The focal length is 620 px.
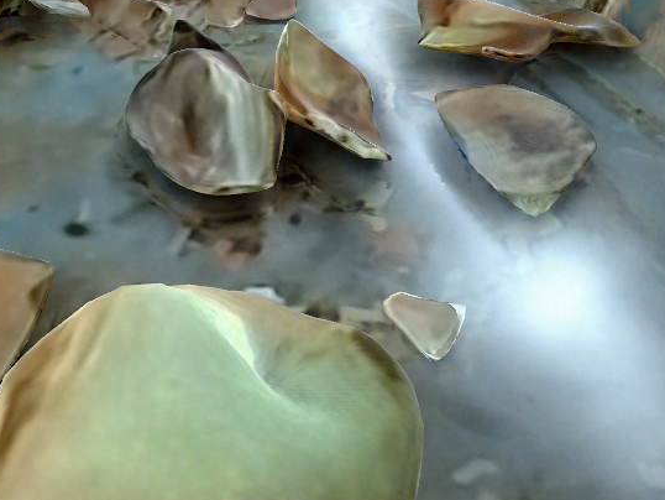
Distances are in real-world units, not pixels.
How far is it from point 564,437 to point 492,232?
8.6 cm

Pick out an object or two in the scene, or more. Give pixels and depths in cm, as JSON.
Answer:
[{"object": "brown onion peel", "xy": [205, 131], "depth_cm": 26.8}, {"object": "grey-brown onion peel", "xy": [516, 141], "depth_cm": 26.7}, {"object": "crumpled orange-brown peel", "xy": [441, 17], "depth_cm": 31.3}]

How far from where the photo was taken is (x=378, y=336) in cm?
21.1

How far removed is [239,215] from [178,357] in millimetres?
140

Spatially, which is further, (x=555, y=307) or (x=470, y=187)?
(x=470, y=187)

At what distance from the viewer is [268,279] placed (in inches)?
8.94

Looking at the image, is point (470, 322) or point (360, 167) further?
point (360, 167)

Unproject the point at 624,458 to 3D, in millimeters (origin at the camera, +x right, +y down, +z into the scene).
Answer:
(85, 60, 182)

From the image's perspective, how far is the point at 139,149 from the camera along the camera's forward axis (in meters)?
0.278

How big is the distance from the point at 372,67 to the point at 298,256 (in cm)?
14.1

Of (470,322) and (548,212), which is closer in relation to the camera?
(470,322)

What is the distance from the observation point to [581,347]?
209 mm

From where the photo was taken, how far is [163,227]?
24.5 centimetres

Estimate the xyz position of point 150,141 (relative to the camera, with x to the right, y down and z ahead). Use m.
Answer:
(-0.075, -0.045, 0.258)

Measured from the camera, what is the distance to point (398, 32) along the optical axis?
35.6 cm

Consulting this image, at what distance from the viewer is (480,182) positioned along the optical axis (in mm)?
266

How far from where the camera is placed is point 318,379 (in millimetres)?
143

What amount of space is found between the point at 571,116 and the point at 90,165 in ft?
0.701
